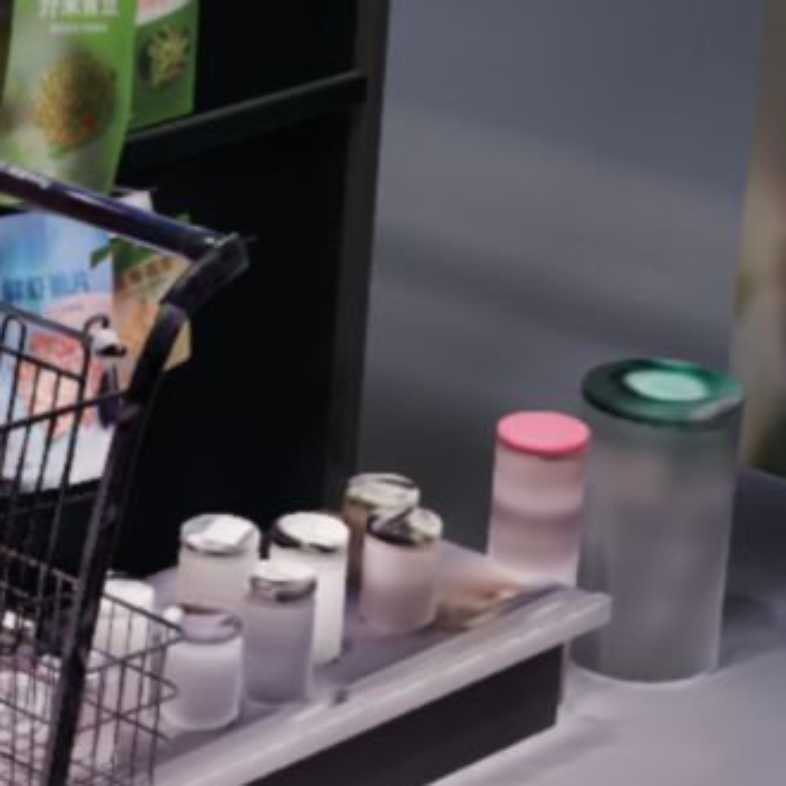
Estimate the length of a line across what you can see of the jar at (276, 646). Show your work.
True span ≈ 16.2 cm
Edge pixels: (274, 704), (281, 559)
Span in pixels = sqrt((281 - 274)^2 + (704 - 559)^2) = 145 px
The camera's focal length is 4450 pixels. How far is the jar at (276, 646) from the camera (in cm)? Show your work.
Depth = focal length * true span / span in pixels = 4450 * 16.2 / 145 = 497.2 cm
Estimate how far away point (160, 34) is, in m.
4.694
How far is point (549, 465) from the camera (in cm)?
529.7
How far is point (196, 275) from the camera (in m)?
3.688
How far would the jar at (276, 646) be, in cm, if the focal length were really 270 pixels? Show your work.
Depth = focal length * true span / span in pixels = 270 * 16.2 / 145 = 30.2 cm
